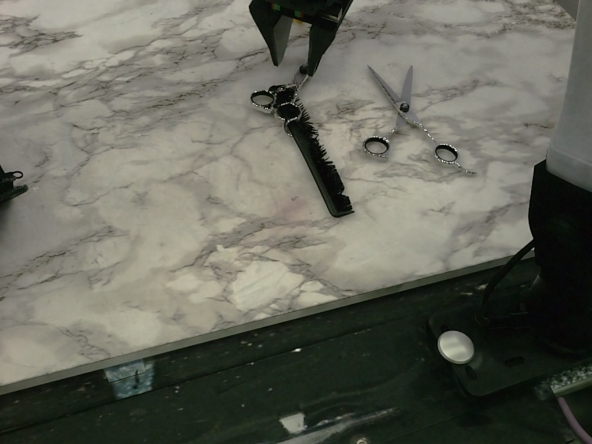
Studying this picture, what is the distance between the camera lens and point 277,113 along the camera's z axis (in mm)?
651

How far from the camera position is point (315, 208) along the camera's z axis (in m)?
0.593

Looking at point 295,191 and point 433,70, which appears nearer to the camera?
point 295,191

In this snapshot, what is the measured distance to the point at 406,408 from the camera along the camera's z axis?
48.4 cm

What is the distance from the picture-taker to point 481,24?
79.2 cm

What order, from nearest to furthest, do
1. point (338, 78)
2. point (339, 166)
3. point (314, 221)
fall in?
point (314, 221) → point (339, 166) → point (338, 78)

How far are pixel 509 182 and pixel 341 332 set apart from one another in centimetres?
22.4

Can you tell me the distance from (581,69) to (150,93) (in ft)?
1.349

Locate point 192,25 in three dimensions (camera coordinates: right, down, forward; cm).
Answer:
(-11.1, -21.1, 74.4)

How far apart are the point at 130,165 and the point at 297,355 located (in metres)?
0.230

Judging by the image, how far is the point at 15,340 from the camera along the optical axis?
0.490m

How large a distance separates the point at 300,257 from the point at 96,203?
6.92 inches

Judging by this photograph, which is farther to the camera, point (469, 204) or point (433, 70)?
point (433, 70)

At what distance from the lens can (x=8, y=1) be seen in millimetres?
742

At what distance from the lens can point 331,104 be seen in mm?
681

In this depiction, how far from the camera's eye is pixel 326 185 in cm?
60.6

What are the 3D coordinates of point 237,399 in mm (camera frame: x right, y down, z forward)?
(-40, 122, 478)
